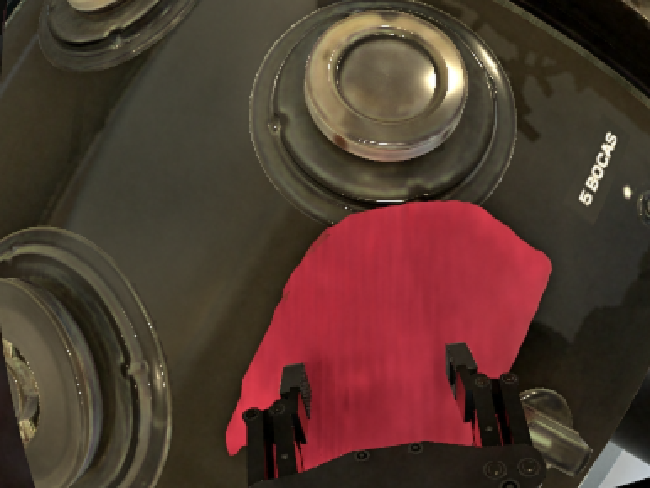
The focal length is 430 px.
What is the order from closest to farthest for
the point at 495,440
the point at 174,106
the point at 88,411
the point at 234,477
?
the point at 495,440 < the point at 88,411 < the point at 234,477 < the point at 174,106

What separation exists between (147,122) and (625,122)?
0.962ft

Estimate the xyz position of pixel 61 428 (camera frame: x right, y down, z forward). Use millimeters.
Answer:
(-143, 97, 185)

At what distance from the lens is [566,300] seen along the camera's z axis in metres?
0.206

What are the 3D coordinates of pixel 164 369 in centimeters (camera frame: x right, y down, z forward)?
(-8.9, 6.8, 21.7)

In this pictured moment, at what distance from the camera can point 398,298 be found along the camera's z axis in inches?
7.53

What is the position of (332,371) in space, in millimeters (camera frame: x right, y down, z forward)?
(3, 59, 194)

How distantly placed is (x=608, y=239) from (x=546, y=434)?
11.6cm

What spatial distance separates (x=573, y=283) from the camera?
0.207 metres

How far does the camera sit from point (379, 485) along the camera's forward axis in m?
0.107

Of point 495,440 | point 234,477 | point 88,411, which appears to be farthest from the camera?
point 234,477

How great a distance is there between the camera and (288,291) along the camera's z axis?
213 mm

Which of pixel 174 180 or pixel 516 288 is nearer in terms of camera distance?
pixel 516 288

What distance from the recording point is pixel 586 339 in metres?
0.202

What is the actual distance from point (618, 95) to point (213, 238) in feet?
0.859

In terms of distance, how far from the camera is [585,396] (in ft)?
0.652

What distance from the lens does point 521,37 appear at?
224 millimetres

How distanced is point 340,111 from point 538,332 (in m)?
0.152

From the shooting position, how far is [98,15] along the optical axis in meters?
0.240

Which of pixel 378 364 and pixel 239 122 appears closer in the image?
pixel 378 364

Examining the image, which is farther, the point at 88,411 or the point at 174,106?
the point at 174,106

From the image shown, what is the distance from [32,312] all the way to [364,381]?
0.580ft

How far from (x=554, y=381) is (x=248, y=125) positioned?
0.221m
